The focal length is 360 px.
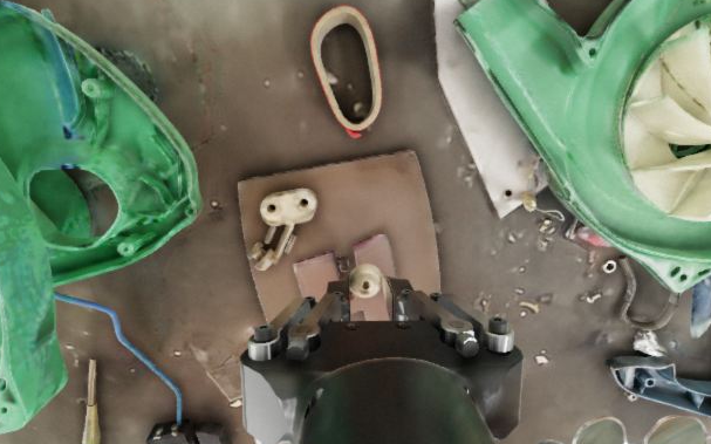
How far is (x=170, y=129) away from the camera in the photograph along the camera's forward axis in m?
0.192

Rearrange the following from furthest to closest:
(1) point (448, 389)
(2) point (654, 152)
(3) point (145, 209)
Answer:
(2) point (654, 152)
(3) point (145, 209)
(1) point (448, 389)

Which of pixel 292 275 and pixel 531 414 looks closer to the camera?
pixel 292 275

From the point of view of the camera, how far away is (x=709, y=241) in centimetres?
24.9

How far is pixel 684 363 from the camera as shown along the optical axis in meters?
0.313

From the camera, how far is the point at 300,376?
10.6 centimetres

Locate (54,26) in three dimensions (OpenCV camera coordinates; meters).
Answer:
(-0.139, -0.090, 0.168)

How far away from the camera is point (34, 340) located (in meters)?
0.150

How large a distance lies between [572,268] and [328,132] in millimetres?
218

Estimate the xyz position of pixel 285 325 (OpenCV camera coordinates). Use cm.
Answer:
(-2.5, 3.6, 12.8)

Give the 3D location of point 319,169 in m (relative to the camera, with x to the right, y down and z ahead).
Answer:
(-0.025, -0.037, 0.253)

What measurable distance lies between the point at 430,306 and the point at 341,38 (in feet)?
0.604

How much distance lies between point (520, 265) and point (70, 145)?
0.999 ft

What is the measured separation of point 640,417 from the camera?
329 mm

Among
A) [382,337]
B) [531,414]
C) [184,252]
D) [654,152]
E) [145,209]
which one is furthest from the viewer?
[531,414]

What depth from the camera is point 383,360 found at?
0.092 m

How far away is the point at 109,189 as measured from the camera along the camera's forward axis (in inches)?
10.28

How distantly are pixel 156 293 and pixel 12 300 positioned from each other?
0.500 feet

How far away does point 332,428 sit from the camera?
0.075 meters

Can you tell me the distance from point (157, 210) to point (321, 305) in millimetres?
131

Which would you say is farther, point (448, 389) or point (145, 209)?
point (145, 209)

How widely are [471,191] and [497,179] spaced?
0.020 metres

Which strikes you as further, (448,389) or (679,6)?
(679,6)
